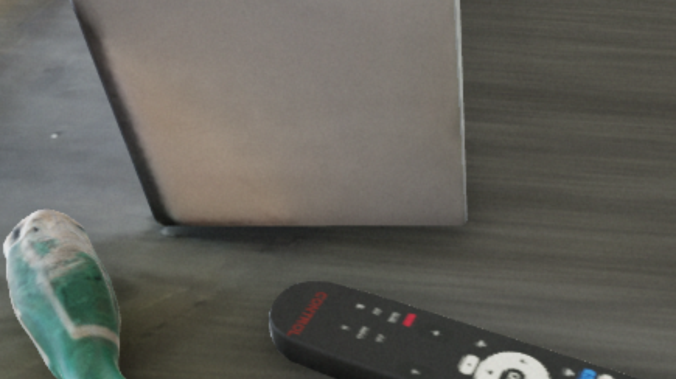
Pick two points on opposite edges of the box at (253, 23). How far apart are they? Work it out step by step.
Real size ≈ 13.7 cm
Endpoints: (79, 25), (459, 22)
Apparent size = √((459 - 79)² + (25 - 22)²) = 380 px
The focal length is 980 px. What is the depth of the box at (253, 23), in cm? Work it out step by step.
Distance from the camera = focal length × real size / apparent size = 980 × 13.7 / 380 = 35.3 cm
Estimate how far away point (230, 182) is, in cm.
40.6
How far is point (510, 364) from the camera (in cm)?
35.9
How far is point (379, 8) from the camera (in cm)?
34.9
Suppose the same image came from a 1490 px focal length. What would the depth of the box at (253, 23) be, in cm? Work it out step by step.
Distance from the camera = focal length × real size / apparent size = 1490 × 13.7 / 380 = 53.7 cm
